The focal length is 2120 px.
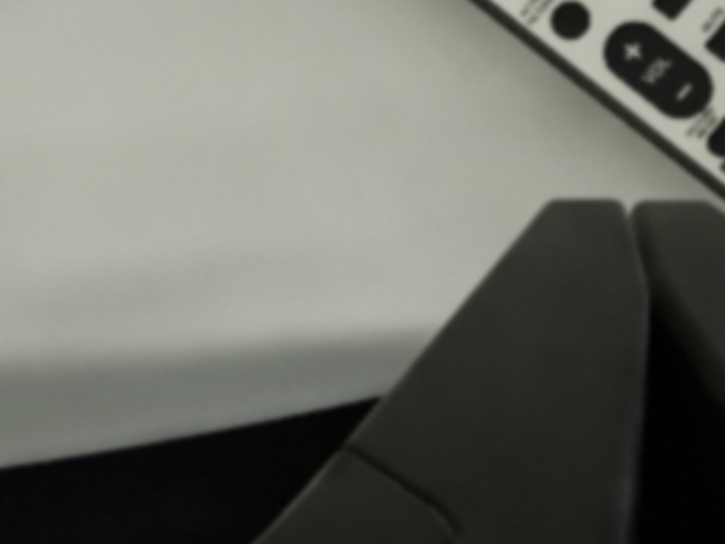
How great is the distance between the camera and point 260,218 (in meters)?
0.414

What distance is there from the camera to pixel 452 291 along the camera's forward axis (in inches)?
16.41

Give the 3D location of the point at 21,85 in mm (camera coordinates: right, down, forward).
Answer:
(-66, -36, 408)

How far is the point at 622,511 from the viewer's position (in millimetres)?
74

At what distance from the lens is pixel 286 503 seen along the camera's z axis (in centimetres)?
124.8

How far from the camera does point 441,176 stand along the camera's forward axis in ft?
1.344

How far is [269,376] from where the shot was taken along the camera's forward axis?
1.390ft

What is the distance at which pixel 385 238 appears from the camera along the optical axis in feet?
1.358

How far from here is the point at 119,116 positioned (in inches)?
16.09

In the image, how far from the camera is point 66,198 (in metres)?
0.414
